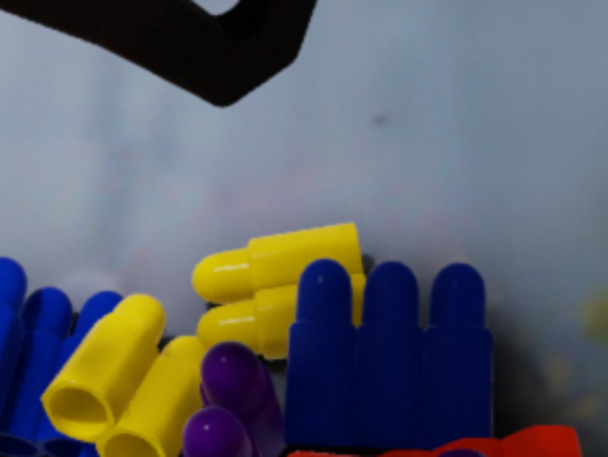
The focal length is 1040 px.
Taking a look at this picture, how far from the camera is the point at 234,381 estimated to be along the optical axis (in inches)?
7.57

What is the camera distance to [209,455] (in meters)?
0.18

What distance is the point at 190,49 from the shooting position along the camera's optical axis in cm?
13.4

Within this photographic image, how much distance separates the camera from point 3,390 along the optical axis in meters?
0.22

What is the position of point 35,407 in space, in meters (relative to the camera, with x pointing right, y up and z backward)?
(-0.057, -0.038, -0.219)

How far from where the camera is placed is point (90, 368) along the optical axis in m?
0.20

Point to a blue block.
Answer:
[419,407]

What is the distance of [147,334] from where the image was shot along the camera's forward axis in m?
0.21

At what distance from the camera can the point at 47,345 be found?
0.23 meters

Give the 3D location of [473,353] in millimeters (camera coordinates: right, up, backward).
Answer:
(34, -25, -208)

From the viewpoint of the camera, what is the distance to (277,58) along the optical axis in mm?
151
